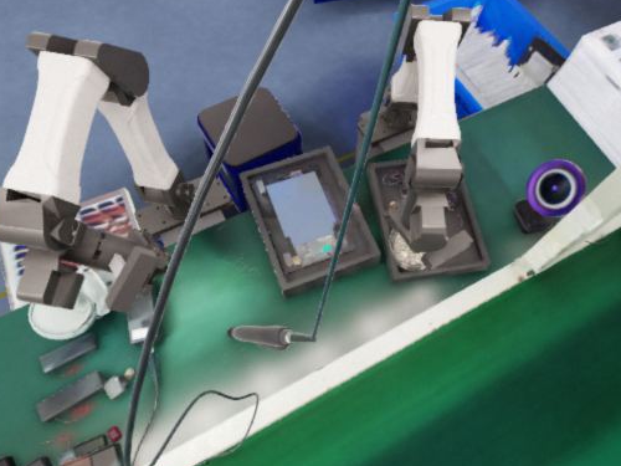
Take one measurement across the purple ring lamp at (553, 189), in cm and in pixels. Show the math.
True size ~ 18.7 cm
Edges: (517, 222), (578, 167)
Size in the image = sqrt((578 - 517)**2 + (222 - 167)**2) = 82 px
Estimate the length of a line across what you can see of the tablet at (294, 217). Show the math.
True size ~ 15.8 cm
Edges: (267, 228), (335, 202)
Size in the image = sqrt((335 - 267)**2 + (228 - 202)**2) = 73 px
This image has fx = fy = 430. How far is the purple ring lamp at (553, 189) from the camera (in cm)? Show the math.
Distance = focal length * true size / size in the image = 430 * 18.7 / 82 = 98.1 cm
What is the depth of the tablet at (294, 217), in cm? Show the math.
Distance = focal length * true size / size in the image = 430 * 15.8 / 73 = 93.1 cm
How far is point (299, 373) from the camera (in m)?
0.84
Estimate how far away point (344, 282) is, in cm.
92.3
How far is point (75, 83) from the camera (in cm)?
53.2
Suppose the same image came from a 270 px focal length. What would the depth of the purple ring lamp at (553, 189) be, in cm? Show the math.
Distance = focal length * true size / size in the image = 270 * 18.7 / 82 = 61.6 cm
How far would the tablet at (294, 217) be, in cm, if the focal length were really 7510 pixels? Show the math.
Distance = focal length * true size / size in the image = 7510 * 15.8 / 73 = 1625.5 cm
